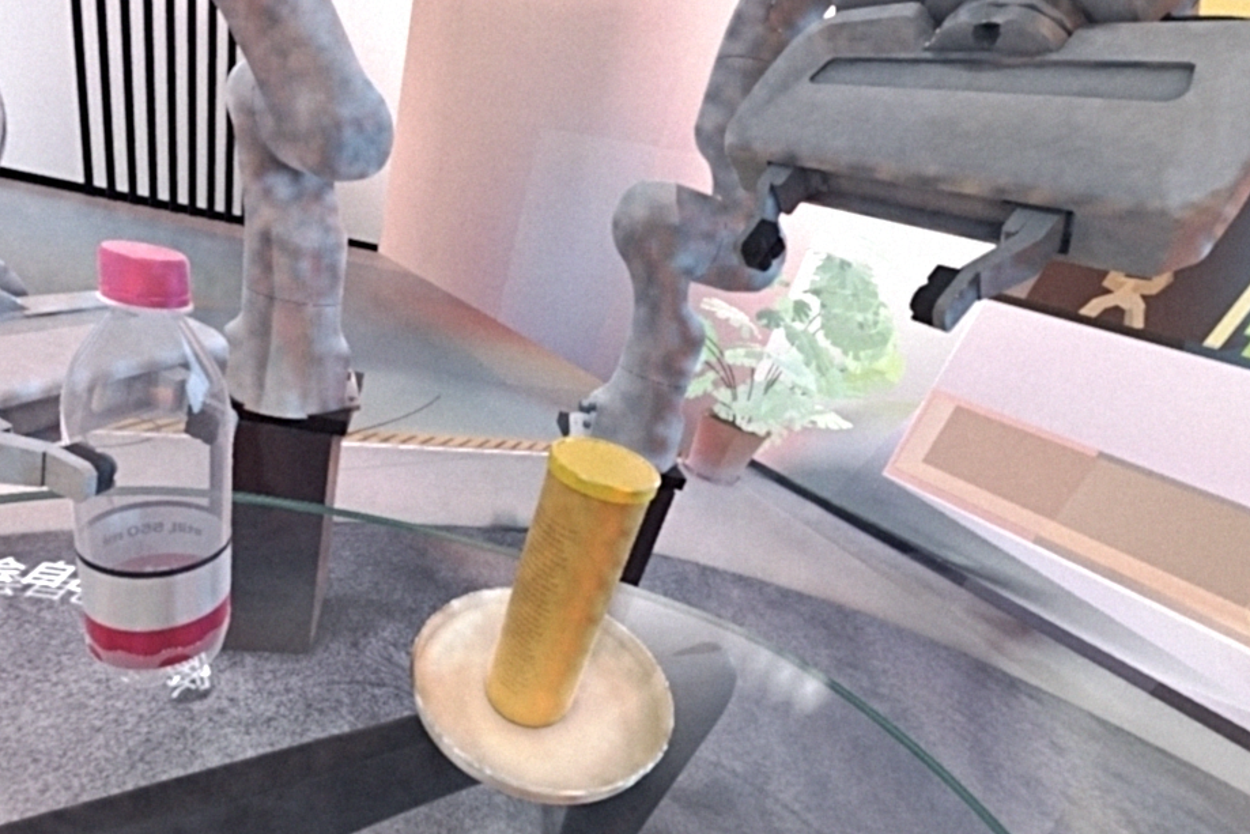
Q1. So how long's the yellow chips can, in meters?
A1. 0.21 meters

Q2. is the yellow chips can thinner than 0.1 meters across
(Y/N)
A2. Y

